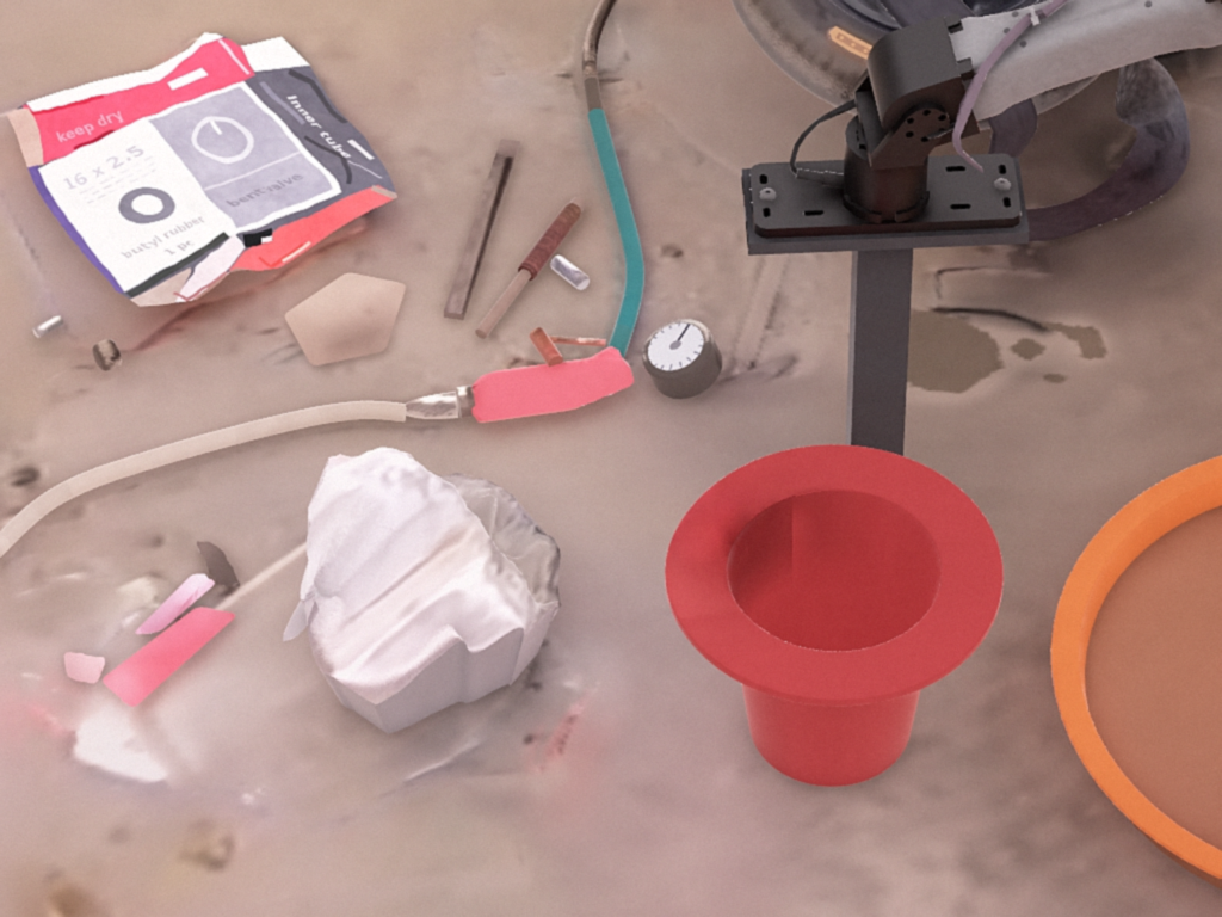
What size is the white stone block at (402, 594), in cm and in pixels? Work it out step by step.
True size ~ 19.2 cm
Edge pixels: (308, 562), (542, 642)
Apparent size = sqrt((542 - 308)**2 + (642 - 562)**2) = 247 px
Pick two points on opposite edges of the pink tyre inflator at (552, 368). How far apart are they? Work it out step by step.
True size ~ 12.2 cm
Edge pixels: (476, 379), (623, 359)
Apparent size = sqrt((623 - 476)**2 + (379 - 359)**2) = 148 px
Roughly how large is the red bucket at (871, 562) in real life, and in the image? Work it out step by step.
True size ~ 22.3 cm
Edge pixels: (744, 701), (917, 462)
Apparent size = sqrt((917 - 744)**2 + (701 - 462)**2) = 295 px
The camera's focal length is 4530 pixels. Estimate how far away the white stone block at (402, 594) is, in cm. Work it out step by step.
Distance from the camera = focal length * true size / apparent size = 4530 * 19.2 / 247 = 352.1 cm
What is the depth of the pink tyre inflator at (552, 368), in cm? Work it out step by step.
Distance from the camera = focal length * true size / apparent size = 4530 * 12.2 / 148 = 373.4 cm
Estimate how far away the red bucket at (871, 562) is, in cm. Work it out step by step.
Distance from the camera = focal length * true size / apparent size = 4530 * 22.3 / 295 = 342.4 cm
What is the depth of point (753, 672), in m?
3.30
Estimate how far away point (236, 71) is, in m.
3.99
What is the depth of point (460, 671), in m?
3.48
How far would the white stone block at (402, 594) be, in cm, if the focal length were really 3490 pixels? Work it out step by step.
Distance from the camera = focal length * true size / apparent size = 3490 * 19.2 / 247 = 271.3 cm
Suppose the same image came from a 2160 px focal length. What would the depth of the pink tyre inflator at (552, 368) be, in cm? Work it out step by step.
Distance from the camera = focal length * true size / apparent size = 2160 * 12.2 / 148 = 178.1 cm
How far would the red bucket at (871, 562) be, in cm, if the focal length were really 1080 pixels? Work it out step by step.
Distance from the camera = focal length * true size / apparent size = 1080 * 22.3 / 295 = 81.6 cm
